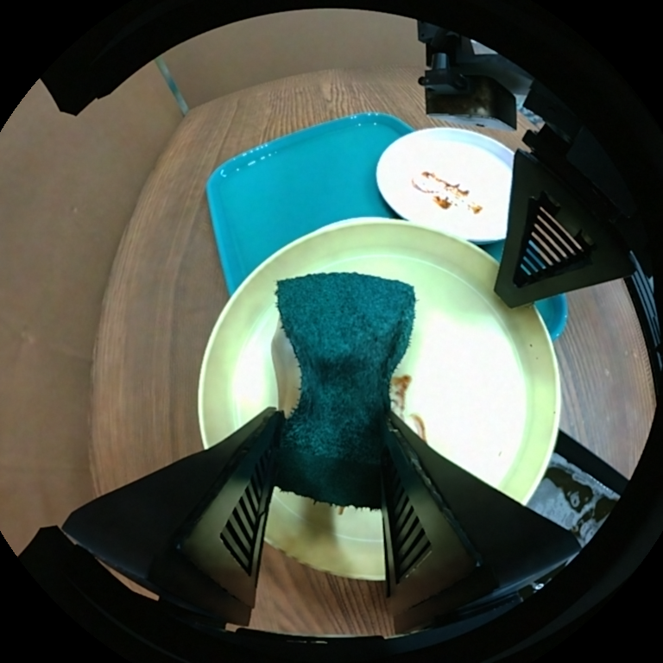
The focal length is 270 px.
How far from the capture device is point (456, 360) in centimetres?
12.9

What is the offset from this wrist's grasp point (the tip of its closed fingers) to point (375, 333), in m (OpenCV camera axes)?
(0.016, -0.034, 0.000)

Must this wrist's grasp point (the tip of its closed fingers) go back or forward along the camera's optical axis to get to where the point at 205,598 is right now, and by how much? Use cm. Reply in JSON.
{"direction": "back", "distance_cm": 6.7}

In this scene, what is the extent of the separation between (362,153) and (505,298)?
0.951 feet

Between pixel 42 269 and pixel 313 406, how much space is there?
374mm

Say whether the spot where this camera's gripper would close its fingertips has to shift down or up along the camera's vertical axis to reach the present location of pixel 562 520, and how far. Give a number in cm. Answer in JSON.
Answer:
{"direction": "down", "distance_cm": 14.1}

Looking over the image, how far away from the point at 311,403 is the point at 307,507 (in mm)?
65

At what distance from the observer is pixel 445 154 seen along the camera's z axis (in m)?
0.261

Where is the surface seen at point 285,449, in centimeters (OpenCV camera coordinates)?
(-1.7, 4.2, 8.9)

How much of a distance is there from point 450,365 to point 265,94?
69.3 centimetres

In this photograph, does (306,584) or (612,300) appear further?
(612,300)

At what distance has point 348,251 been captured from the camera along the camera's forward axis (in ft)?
0.494

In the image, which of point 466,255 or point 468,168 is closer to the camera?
point 466,255

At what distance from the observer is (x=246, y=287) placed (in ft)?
0.440

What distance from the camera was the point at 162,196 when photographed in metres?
0.347

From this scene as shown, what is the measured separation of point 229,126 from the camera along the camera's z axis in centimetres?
39.8

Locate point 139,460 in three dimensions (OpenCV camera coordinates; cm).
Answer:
(-20.8, 14.0, 21.3)

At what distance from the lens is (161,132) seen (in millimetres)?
405

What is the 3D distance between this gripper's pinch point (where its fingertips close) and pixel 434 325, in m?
0.079

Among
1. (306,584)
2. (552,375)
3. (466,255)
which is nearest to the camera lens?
(552,375)

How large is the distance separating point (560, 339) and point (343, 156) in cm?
33.9

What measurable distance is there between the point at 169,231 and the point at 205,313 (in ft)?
0.541

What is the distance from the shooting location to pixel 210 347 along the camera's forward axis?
0.407ft

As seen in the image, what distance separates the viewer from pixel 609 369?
0.574ft

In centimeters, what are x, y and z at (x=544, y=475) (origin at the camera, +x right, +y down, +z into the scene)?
(18.5, 12.5, 15.6)

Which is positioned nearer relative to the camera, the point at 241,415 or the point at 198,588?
the point at 198,588

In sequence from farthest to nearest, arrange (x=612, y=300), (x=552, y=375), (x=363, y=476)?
(x=612, y=300) → (x=552, y=375) → (x=363, y=476)
